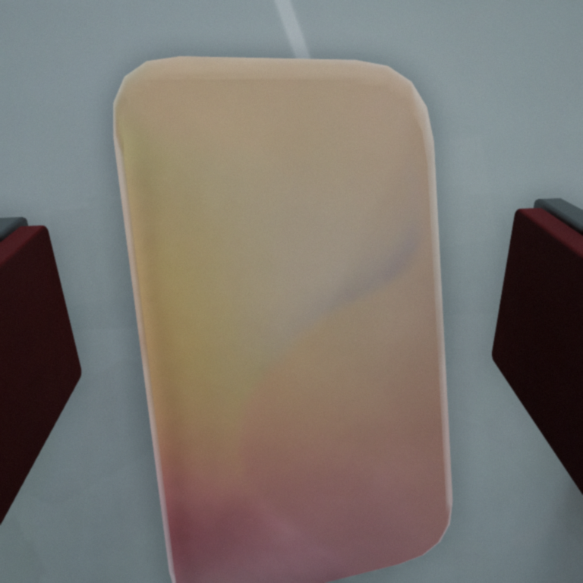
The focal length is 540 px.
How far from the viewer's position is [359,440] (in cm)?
7.5

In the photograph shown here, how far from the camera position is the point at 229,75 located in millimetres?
62

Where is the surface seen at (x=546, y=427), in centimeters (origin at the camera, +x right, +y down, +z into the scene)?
(3.0, 1.6, 6.4)

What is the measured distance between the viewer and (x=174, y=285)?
0.220 ft

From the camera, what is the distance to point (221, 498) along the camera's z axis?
0.08 meters

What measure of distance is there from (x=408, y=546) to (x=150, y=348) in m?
0.05

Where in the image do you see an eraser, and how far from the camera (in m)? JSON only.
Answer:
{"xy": [293, 180], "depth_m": 0.064}

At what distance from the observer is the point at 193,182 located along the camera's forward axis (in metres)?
0.06

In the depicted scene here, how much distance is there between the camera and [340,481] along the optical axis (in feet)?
0.25

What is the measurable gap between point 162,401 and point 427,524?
4.3cm

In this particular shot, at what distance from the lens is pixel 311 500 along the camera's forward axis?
77mm

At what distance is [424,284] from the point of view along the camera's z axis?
2.73 inches

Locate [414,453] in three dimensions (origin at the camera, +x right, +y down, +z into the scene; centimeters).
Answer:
(1.7, 2.3, 7.6)

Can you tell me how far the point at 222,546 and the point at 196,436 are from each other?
1.9cm

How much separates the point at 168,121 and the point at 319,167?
0.02 meters
